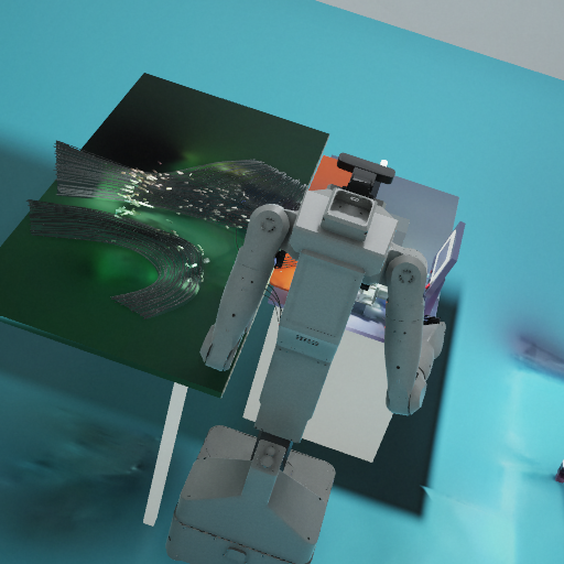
**Question:** How far back from the lens is point x=382, y=377, in m? Return JSON.
**Answer:** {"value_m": 3.89}

**Question:** How far apart are point x=382, y=377 and point x=362, y=393 in real space, point to point, in m? Return JSON.
**Answer:** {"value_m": 0.12}

**Question:** From the camera, how far is point x=56, y=224, in m? Return JSON.
**Answer:** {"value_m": 3.59}

**Question:** Quick check: how far is point x=61, y=173 from point x=229, y=210, in m? Return JSON.
**Answer:** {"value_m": 0.66}

